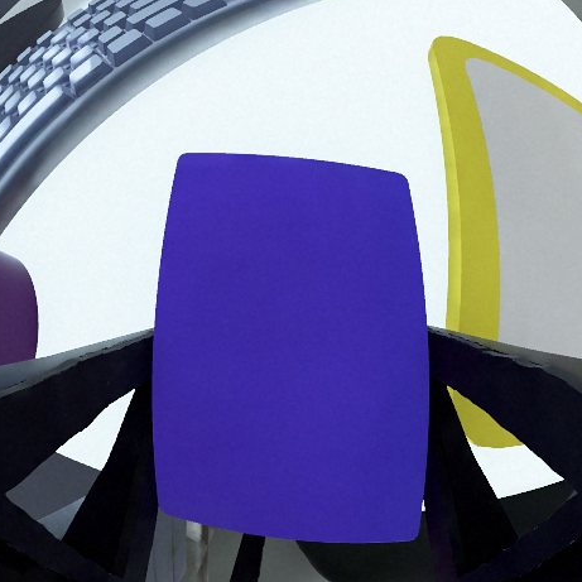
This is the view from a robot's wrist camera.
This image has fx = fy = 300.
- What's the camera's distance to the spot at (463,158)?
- I'd say 9.7 cm.
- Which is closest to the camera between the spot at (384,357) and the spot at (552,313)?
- The spot at (384,357), by the look of it.
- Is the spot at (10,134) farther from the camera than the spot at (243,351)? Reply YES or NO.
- YES
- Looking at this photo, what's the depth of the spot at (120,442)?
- That's 5.4 cm.
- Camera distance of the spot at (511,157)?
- About 9.7 cm.
